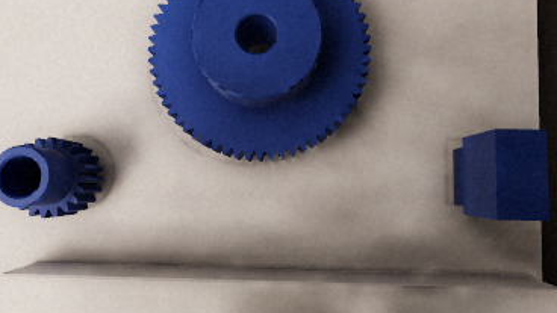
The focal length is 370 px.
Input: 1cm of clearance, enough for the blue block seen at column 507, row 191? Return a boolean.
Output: False
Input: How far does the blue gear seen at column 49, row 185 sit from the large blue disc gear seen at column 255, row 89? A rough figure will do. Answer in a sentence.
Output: The 3D distance between the large blue disc gear seen at column 255, row 89 and the blue gear seen at column 49, row 185 comes to 6cm.
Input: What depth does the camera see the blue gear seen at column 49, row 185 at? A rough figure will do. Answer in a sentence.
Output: Measured from the camera, the blue gear seen at column 49, row 185 is 9cm away.
